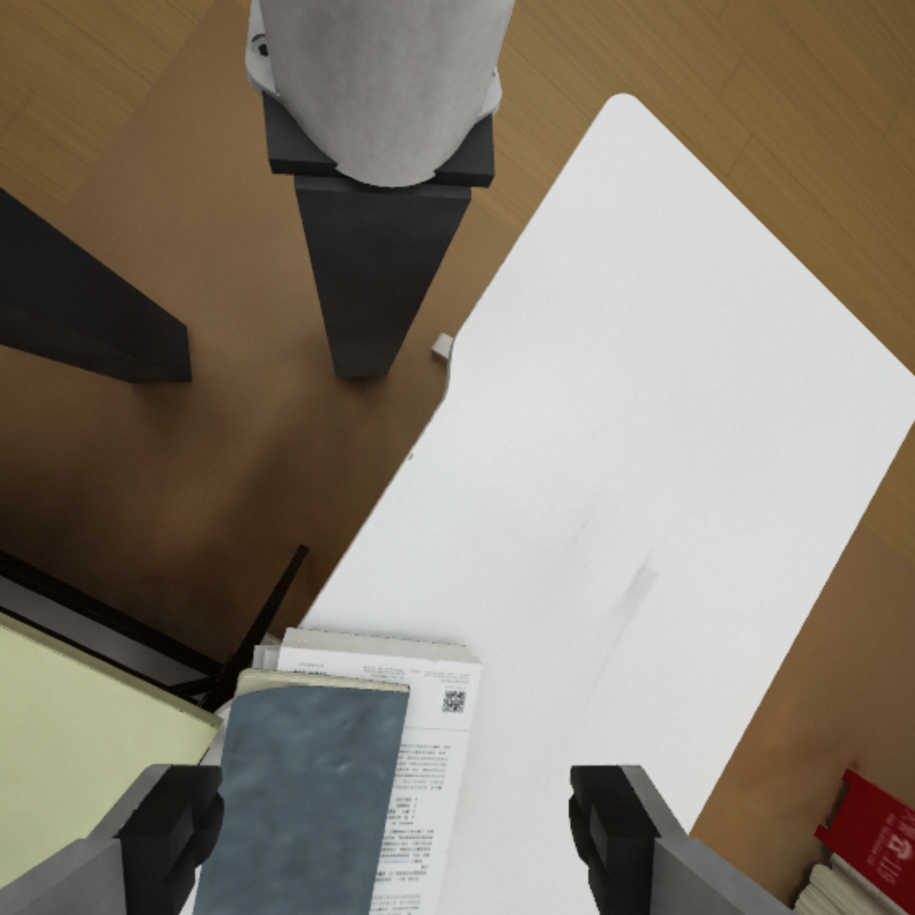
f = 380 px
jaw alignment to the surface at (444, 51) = Right by 1.7 centimetres, then up by 29.3 centimetres
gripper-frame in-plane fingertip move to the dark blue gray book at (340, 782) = Left by 6.8 centimetres, then down by 21.9 centimetres
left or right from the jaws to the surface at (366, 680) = Left
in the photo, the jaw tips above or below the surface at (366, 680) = Below
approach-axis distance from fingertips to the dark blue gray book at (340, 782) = 22.3 centimetres
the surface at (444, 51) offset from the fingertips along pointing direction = 15.6 centimetres
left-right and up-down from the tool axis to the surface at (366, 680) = Left by 4.7 centimetres, then down by 13.8 centimetres
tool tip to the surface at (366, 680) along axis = 24.1 centimetres
